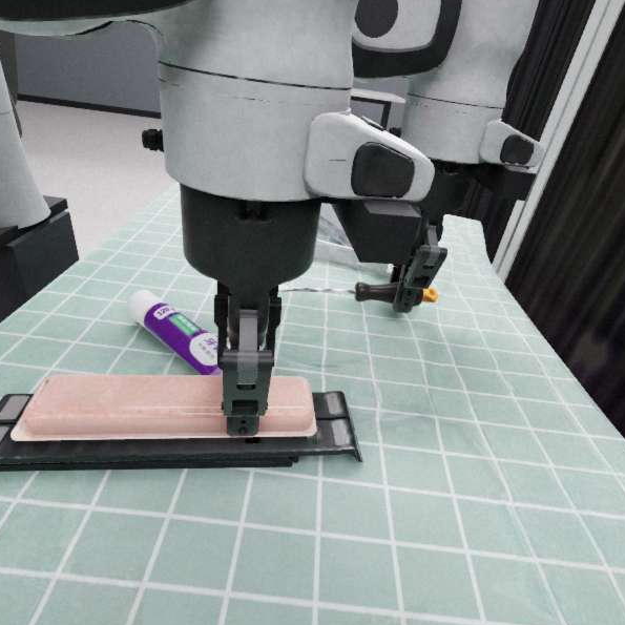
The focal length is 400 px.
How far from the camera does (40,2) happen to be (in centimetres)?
11.7

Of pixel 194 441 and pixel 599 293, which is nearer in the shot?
pixel 194 441

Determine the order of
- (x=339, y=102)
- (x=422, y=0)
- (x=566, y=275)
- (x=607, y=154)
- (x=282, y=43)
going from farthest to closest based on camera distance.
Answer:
(x=566, y=275) > (x=607, y=154) > (x=422, y=0) > (x=339, y=102) > (x=282, y=43)

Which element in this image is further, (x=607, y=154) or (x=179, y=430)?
(x=607, y=154)

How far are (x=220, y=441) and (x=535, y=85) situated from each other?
946 mm

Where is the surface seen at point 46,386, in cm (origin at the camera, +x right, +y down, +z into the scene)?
(-18.5, 5.1, 27.8)

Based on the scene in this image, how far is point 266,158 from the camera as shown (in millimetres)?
164

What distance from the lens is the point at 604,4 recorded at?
64.3cm

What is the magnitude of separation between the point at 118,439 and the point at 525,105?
3.251 feet

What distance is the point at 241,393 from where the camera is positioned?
21.3 cm

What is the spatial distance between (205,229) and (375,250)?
3.27 inches

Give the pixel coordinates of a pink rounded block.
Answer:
(132, 403)

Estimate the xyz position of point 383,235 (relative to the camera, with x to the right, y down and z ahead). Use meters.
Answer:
(0.034, -0.036, 0.190)

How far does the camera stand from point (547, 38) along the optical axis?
80.4 centimetres

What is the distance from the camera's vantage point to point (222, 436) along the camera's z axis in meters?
0.283

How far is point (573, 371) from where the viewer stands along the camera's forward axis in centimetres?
74.7

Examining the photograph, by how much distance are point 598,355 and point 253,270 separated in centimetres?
73.5

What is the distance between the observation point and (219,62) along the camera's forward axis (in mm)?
147
